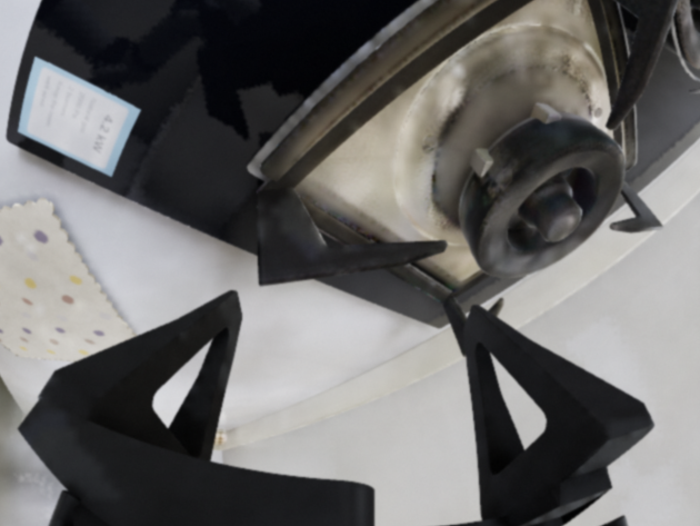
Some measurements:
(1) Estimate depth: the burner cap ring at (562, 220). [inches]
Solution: 6.3
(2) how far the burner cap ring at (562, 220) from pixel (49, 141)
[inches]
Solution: 11.3
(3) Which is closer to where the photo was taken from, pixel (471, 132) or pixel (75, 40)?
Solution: pixel (75, 40)
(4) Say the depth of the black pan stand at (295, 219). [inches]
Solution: 5.7
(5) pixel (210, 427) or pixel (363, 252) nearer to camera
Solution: pixel (210, 427)
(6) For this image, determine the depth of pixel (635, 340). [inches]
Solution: 9.3
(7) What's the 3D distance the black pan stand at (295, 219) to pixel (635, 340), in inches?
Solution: 14.1
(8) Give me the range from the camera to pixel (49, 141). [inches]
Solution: 3.9
